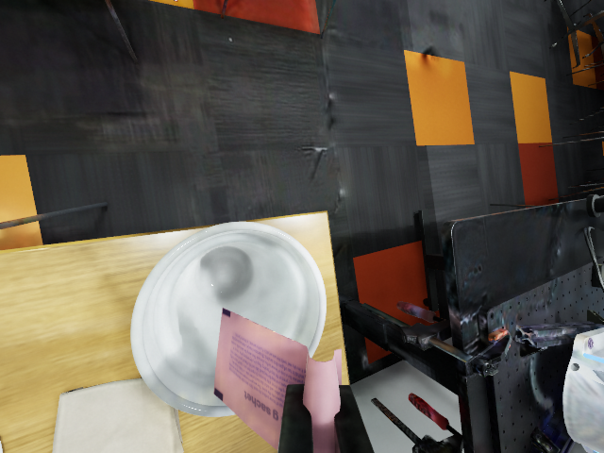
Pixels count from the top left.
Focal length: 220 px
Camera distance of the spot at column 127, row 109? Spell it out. eight hundred fifty-six millimetres
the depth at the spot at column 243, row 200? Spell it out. one thousand fourteen millimetres
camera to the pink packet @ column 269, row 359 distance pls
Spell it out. seventy-six millimetres
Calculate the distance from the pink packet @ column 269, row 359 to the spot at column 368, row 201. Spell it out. one thousand two hundred eighty-seven millimetres
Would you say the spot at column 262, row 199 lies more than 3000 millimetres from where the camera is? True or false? false
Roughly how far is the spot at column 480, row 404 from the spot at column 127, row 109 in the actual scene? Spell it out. one thousand two hundred eighty-seven millimetres
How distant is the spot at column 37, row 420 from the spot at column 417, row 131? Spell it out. one thousand seven hundred seventy-six millimetres
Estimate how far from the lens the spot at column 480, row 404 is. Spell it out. three hundred thirty-five millimetres
